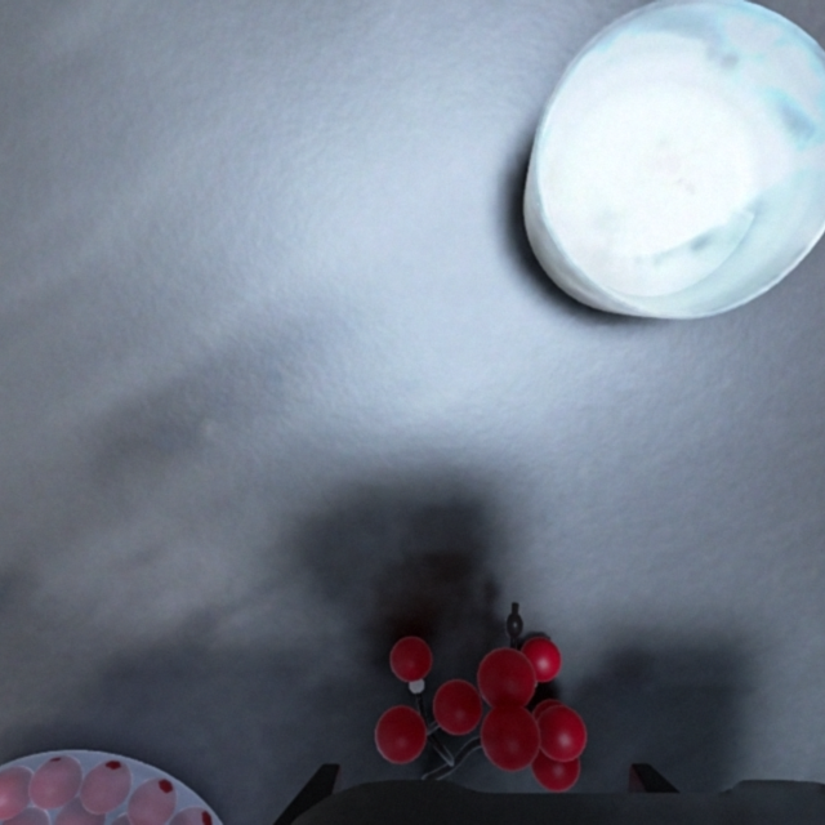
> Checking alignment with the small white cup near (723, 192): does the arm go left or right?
Right.
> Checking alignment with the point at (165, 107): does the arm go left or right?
Left.
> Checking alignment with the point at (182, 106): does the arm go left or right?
Left.
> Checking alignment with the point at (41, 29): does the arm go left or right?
Left.
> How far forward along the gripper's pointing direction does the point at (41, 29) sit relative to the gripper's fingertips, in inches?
1.4 in.
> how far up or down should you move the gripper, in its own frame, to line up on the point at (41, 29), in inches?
Up: 6.8 in.
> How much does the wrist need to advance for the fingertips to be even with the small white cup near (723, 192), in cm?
2.0 cm.
